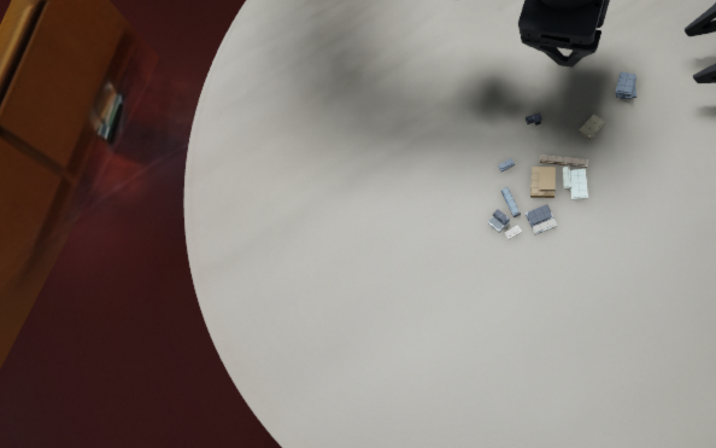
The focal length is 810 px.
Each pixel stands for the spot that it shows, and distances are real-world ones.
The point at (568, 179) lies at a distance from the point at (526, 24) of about 18.8 centimeters.
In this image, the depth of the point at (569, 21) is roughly 69.8 centimeters.
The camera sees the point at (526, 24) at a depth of 70.8 centimeters.
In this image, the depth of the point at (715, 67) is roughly 76.2 centimeters.
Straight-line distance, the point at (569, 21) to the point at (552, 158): 18.1 centimeters.
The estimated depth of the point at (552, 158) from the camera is 84.4 centimeters.
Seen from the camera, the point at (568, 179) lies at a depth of 83.0 centimeters.
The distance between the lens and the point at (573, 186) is 82.9 centimeters.
